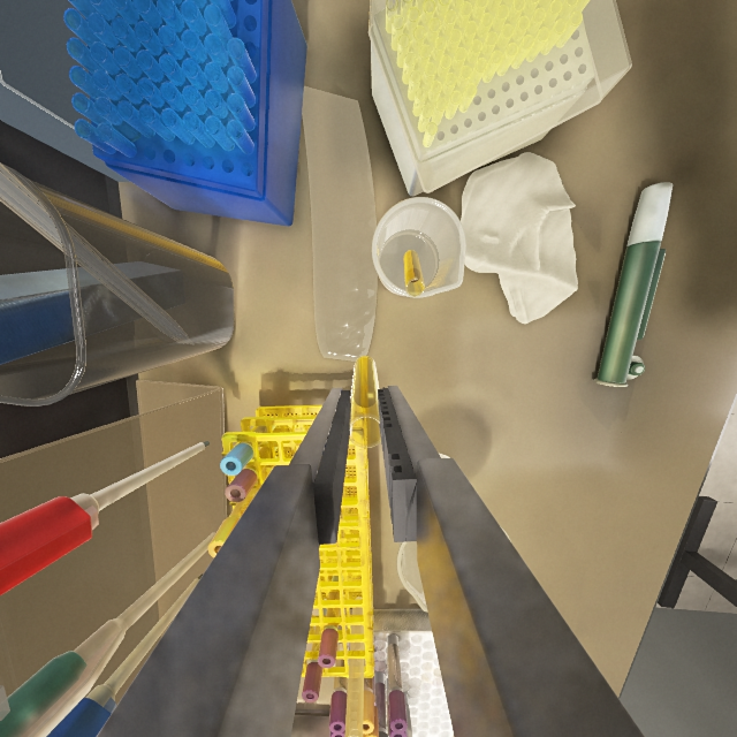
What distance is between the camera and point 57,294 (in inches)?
5.74

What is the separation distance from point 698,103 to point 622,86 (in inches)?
2.49

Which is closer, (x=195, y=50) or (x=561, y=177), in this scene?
(x=195, y=50)

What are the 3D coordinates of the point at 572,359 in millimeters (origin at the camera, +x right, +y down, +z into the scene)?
(196, -8, 252)

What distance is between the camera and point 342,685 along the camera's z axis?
25.3cm

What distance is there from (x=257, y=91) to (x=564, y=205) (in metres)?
0.230

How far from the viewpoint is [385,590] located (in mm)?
309

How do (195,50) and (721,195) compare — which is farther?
(721,195)

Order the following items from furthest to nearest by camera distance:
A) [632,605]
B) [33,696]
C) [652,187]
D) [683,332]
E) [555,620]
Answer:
[632,605] → [683,332] → [652,187] → [33,696] → [555,620]

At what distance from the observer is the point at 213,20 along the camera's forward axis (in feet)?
0.456

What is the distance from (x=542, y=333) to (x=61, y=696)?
1.295 ft

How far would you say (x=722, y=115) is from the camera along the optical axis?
211 mm

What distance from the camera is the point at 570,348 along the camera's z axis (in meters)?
0.250

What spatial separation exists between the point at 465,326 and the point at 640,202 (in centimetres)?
16.7

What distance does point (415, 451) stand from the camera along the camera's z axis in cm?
5.0

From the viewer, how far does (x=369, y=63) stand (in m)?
0.206

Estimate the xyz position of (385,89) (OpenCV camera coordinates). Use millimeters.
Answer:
(11, -190, 179)
